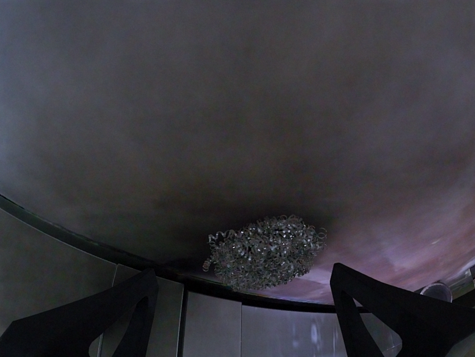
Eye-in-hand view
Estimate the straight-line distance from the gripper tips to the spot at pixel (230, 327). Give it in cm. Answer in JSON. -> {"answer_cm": 7.5}
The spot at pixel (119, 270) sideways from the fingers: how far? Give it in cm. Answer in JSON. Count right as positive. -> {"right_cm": -7.7}
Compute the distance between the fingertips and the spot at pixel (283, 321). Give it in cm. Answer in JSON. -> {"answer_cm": 12.6}
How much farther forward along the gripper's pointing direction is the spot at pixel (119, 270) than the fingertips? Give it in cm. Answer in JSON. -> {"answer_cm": 1.6}
